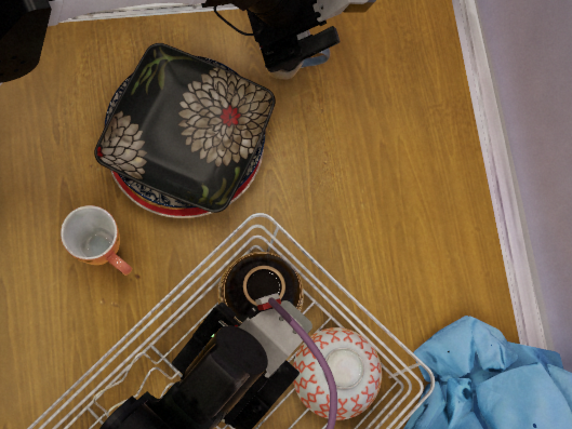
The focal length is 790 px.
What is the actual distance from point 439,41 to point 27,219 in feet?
2.14

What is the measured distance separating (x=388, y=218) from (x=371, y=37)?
282mm

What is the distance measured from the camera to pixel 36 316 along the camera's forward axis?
104.6cm

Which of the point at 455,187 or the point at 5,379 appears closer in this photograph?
the point at 5,379

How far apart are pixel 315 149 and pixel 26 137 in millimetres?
406

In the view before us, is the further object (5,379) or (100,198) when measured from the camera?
(100,198)

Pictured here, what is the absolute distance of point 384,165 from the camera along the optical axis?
1131 mm

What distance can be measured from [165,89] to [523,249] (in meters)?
0.56

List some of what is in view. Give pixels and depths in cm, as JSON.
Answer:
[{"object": "orange-red mug", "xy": [91, 231], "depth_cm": 106.5}, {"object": "black square plate", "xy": [222, 118], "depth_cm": 108.1}]

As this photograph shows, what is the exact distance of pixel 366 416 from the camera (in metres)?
1.01

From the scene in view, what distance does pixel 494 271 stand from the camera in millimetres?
1102

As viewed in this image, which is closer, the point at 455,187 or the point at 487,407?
the point at 487,407

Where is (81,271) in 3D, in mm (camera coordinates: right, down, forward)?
(-275, 77, 1064)

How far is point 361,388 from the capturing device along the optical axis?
979mm

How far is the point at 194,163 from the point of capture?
1.06 metres

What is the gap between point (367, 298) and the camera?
1.08m

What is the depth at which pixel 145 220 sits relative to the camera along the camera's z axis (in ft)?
3.57

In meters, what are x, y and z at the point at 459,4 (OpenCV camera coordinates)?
(0.270, -0.328, 1.224)
